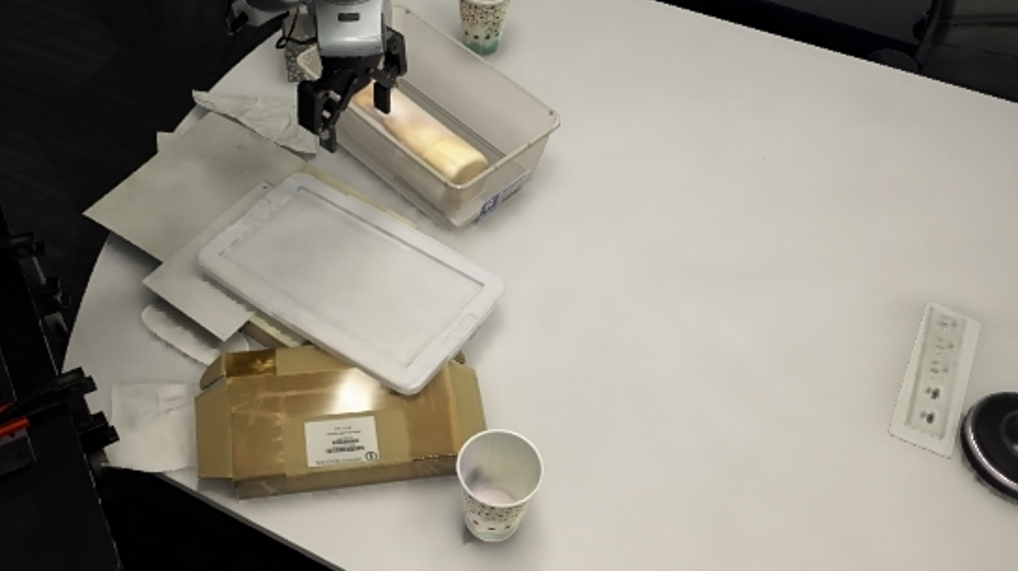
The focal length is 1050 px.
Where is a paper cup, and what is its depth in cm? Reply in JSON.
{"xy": [505, 463], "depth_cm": 111.7}
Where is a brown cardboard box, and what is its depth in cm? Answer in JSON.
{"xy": [318, 437], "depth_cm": 113.6}
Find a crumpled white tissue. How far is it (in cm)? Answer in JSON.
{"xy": [268, 120], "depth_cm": 146.1}
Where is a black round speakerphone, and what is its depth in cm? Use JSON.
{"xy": [1002, 437], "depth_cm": 118.7}
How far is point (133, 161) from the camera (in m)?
2.456
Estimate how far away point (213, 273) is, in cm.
125.3
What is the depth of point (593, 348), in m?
1.289
